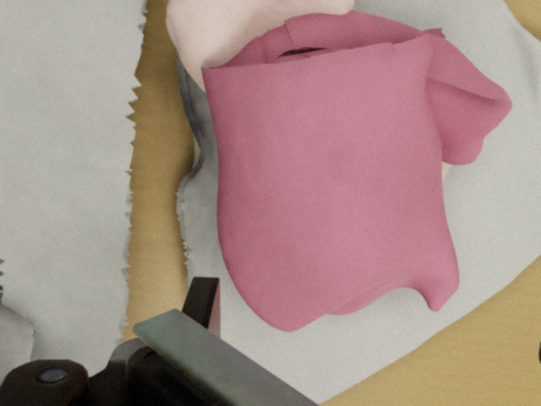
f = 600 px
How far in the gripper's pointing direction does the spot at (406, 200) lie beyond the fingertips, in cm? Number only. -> 9.3
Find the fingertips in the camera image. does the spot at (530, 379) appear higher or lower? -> lower
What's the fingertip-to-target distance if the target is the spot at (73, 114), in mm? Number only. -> 158
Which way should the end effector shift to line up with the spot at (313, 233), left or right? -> left
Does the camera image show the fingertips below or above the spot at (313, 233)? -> below
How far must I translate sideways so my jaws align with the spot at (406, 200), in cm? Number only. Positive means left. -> -2.8
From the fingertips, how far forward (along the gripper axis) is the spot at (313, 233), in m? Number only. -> 0.067
